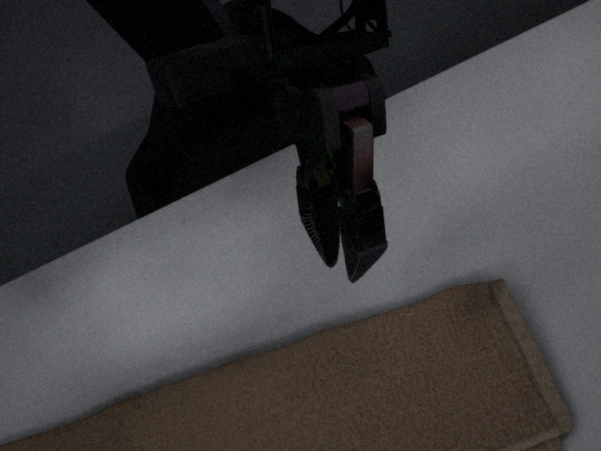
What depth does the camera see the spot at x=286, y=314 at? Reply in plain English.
Measured from the camera, the spot at x=286, y=314 is 608 millimetres away.
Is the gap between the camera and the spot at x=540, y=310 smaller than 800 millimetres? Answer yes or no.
yes
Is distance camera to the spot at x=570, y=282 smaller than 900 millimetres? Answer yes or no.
yes
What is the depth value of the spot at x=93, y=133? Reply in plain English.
From where the picture was taken, the spot at x=93, y=133 is about 1745 millimetres away.
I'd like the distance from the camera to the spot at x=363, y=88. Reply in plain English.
The distance from the camera to the spot at x=363, y=88 is 399 millimetres.
